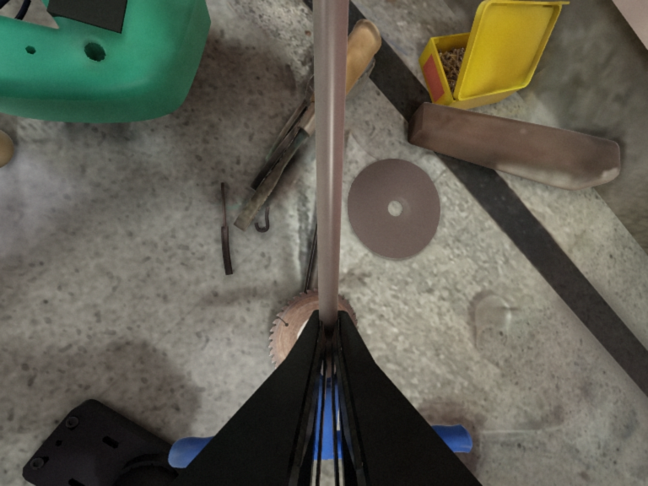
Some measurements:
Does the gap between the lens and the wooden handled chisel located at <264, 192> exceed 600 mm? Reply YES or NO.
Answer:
NO.
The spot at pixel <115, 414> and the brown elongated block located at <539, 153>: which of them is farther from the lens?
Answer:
brown elongated block located at <539, 153>
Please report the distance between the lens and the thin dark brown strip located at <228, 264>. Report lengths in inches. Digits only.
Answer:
9.6
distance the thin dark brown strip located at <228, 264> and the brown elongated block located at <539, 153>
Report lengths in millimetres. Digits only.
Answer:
382
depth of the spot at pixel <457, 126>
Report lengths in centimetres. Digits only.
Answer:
26.6
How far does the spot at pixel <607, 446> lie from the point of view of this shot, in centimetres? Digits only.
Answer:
33.3
